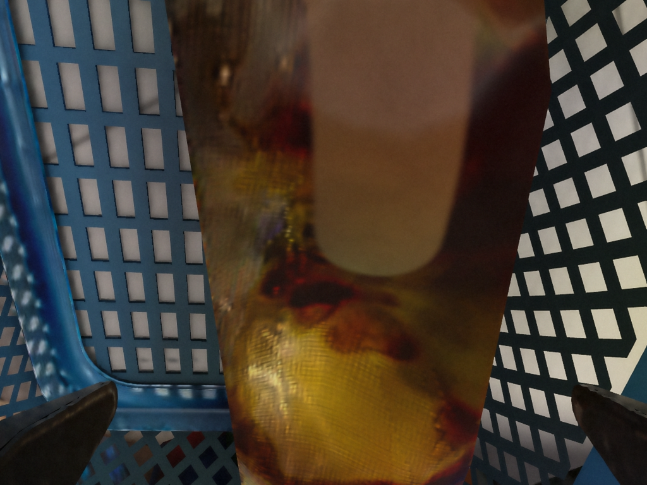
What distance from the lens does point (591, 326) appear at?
0.197m

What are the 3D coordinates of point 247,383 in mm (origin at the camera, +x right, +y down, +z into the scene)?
(-24, 44, 164)

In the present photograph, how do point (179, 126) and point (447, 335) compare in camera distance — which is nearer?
point (447, 335)

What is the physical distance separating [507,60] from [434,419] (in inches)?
4.78

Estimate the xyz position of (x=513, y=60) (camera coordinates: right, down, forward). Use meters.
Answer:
(0.037, -0.036, 0.103)

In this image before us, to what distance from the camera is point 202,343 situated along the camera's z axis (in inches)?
12.37

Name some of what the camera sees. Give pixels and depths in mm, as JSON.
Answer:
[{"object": "blue plastic basket", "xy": [181, 410], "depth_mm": 334}]

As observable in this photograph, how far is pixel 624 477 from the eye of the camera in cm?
9.6

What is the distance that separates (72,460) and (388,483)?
0.127 metres

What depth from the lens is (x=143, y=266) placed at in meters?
0.283

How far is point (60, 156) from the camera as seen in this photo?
9.79 inches

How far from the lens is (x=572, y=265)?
0.669 ft

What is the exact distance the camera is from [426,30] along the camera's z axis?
104mm

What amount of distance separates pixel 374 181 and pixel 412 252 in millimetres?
25

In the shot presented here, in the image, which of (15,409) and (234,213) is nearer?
(234,213)

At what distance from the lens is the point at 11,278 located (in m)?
0.263

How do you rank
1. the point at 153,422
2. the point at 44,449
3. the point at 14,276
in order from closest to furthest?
the point at 44,449
the point at 14,276
the point at 153,422

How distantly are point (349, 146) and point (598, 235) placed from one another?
0.121m
